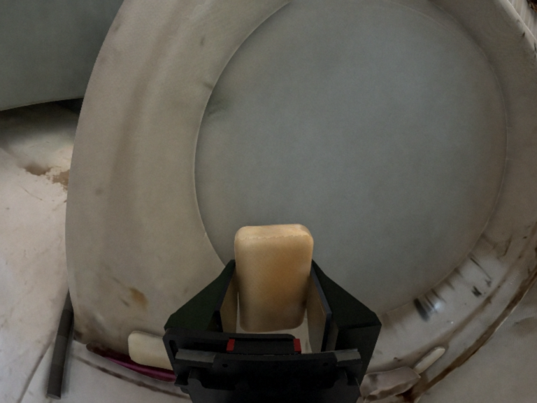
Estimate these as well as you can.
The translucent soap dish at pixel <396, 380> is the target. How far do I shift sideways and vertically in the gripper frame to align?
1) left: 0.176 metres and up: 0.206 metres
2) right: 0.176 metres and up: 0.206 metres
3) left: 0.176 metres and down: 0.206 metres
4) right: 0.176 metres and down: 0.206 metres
4)
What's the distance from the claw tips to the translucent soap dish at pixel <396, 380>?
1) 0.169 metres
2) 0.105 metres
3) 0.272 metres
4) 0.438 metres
3)
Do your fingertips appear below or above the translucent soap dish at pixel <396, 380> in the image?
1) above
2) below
1)
